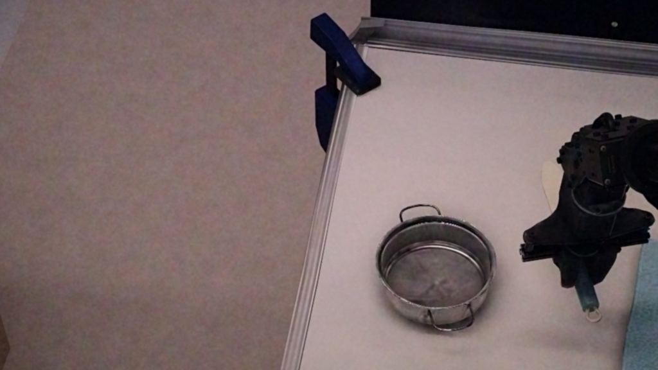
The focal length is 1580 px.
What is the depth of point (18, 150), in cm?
242.5
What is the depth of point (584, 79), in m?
1.459
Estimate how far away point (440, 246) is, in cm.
132.2
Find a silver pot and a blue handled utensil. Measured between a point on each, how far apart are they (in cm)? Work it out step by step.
Silver pot: pixel (417, 285), depth: about 129.4 cm
Blue handled utensil: pixel (588, 304), depth: about 120.2 cm
Difference in the image plane: about 12.5 cm
Depth difference = 129.4 - 120.2 = 9.2 cm
Total distance = sqrt(difference in the image plane^2 + depth difference^2) = sqrt(12.5^2 + 9.2^2) = 15.5 cm
